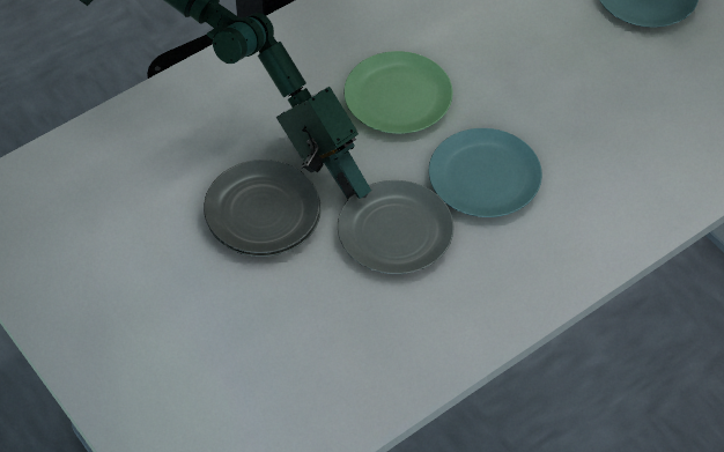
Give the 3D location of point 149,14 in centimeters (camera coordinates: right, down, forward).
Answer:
(-52.2, -52.0, 373.0)

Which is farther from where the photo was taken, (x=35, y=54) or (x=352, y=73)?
(x=35, y=54)

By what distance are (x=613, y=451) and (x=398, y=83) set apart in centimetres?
93.2

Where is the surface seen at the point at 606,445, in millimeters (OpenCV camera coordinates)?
(488, 439, 3032)

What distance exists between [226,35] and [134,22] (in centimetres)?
146.5

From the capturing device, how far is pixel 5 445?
119.32 inches

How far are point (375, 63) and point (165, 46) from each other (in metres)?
1.189

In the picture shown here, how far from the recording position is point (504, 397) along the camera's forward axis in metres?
3.097

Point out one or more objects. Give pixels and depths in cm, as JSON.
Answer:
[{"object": "grey plate", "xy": [393, 230], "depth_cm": 239.8}, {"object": "teal plate", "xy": [497, 177], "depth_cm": 246.1}, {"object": "green plate", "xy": [426, 90], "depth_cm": 257.0}]

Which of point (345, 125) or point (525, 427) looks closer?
point (345, 125)

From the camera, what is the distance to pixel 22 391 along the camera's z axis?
3.104 m

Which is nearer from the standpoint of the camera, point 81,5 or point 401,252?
point 401,252

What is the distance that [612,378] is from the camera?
3.123m

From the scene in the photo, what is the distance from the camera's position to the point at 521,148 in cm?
248.6

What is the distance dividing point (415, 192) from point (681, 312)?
1.011 meters

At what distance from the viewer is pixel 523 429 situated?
3053 millimetres

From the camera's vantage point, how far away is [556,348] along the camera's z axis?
3.165 metres

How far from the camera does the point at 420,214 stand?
7.927ft
